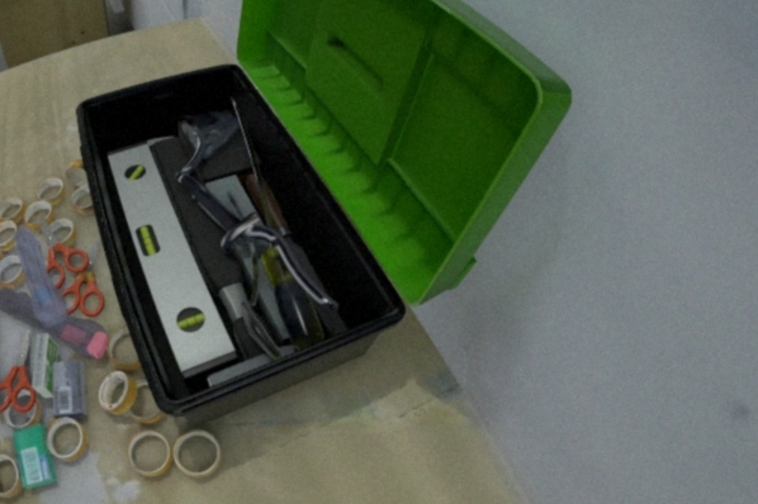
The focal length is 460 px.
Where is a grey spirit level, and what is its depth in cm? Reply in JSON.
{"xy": [183, 309], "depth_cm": 38.9}
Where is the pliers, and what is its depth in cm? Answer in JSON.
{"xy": [237, 231], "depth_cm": 40.3}
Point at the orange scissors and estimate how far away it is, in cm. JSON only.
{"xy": [86, 279], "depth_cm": 41.2}
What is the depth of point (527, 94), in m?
0.221
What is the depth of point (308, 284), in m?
0.381
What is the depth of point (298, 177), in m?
0.430
